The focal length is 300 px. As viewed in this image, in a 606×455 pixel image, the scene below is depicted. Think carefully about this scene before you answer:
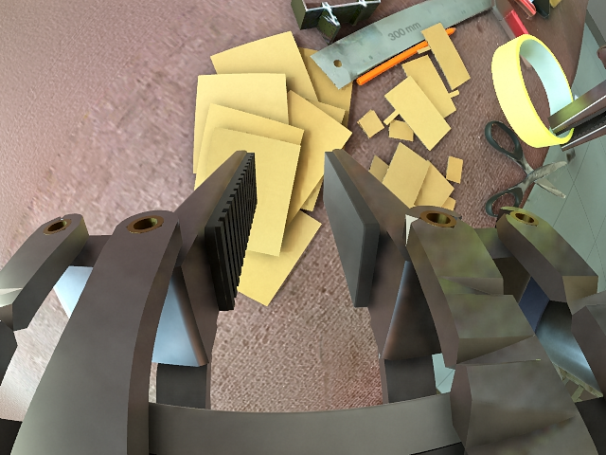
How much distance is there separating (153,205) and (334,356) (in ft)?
0.723

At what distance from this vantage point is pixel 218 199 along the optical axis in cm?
6.4

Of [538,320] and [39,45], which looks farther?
[538,320]

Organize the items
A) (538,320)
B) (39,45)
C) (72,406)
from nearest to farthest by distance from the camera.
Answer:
(72,406)
(39,45)
(538,320)

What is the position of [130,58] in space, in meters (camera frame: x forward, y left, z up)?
(0.208, 0.157, 0.154)

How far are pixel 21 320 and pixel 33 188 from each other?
0.987 feet

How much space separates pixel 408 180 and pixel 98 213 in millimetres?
281

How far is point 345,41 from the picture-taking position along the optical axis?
0.228m

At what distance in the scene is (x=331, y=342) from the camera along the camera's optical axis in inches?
10.71

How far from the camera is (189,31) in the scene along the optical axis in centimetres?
21.4

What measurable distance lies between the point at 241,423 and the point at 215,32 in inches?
11.15

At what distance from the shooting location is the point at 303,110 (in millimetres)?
228

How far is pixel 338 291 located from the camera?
266mm

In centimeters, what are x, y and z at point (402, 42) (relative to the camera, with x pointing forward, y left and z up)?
(23.6, -9.6, 17.8)

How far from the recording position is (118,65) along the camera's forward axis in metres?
0.208

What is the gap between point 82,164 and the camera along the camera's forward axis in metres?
0.215

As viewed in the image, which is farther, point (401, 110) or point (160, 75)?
point (401, 110)
